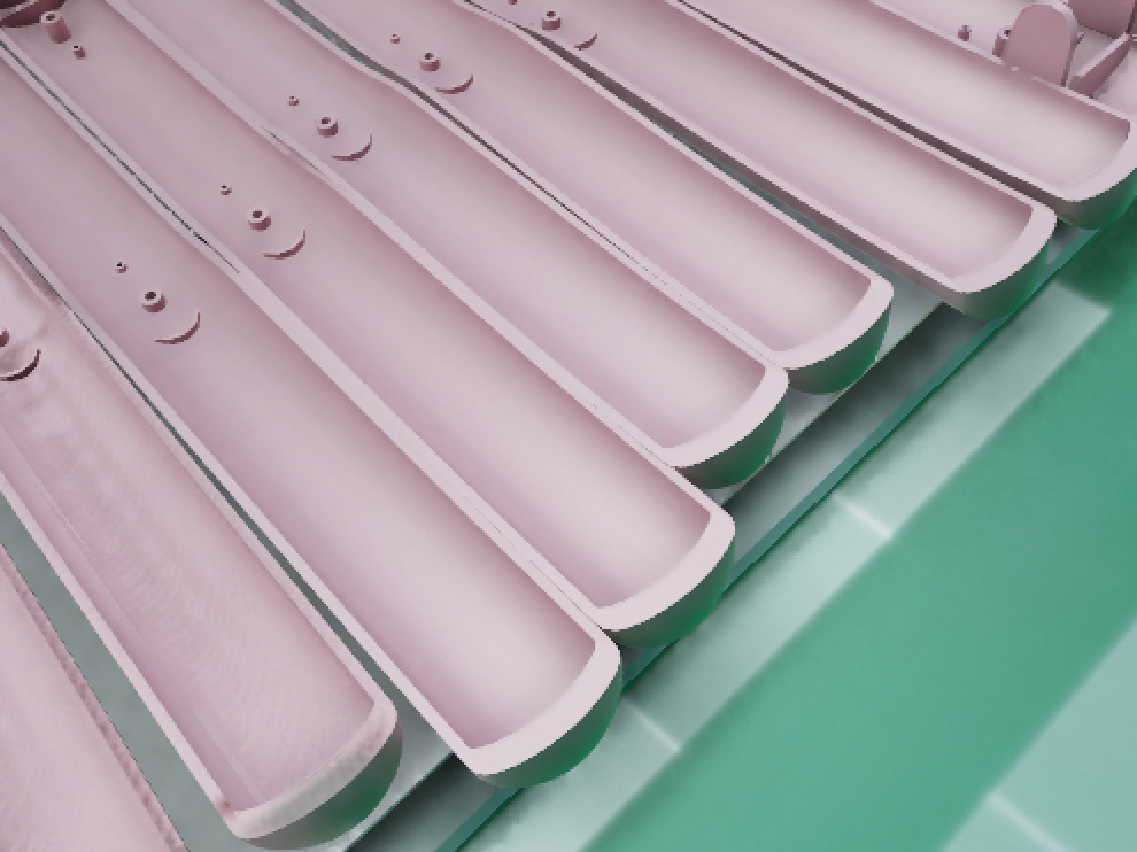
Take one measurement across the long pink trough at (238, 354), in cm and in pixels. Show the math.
Physical span ≈ 3.0 cm
Opposite edges: (170, 423), (279, 313)
Apparent span = sqrt((279 - 170)^2 + (423 - 313)^2) = 155 px
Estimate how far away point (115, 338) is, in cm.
20.1
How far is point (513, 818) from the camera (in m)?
0.184
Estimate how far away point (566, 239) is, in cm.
20.5
